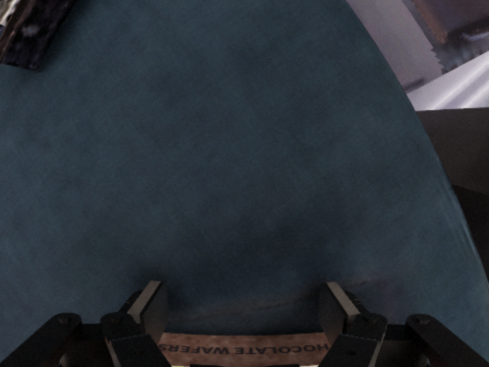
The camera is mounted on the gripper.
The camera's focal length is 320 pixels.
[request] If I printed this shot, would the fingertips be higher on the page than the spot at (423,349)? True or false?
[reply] True.
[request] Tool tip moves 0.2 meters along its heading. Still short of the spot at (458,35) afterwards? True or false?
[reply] False.
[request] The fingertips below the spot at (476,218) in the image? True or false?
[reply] True.
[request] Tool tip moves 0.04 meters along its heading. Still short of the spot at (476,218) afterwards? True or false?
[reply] False.
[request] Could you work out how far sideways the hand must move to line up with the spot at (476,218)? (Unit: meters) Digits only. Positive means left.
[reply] -0.156
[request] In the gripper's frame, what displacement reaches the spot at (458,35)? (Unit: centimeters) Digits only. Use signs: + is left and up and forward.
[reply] [-21.5, 19.4, 10.9]
